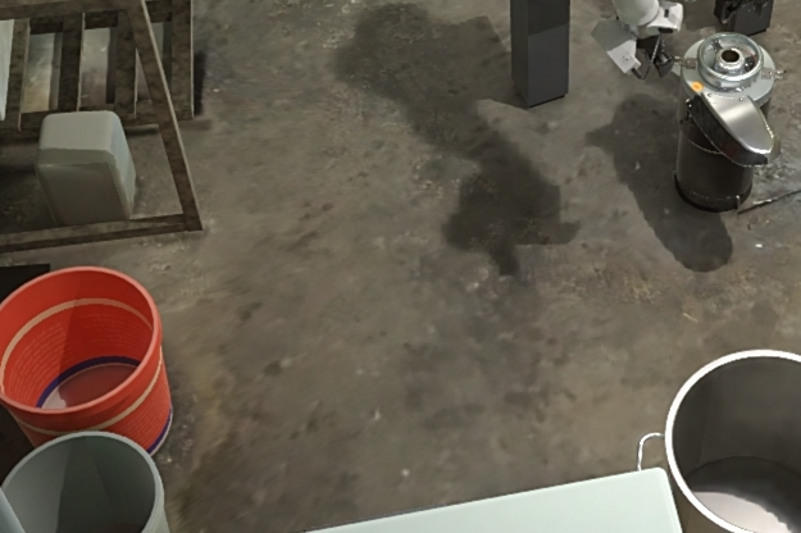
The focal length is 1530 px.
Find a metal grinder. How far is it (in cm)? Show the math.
Location: (736, 76)
Opposite edges: (691, 115), (772, 89)
Apparent size = √((772 - 691)² + (115 - 89)²) = 85 px
Actual size ≈ 19.7 cm
Distance = focal length · actual size / apparent size = 1530 · 19.7 / 85 = 354.6 cm
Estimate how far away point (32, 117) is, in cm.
386.3
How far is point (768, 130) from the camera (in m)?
3.445
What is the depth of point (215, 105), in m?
3.971
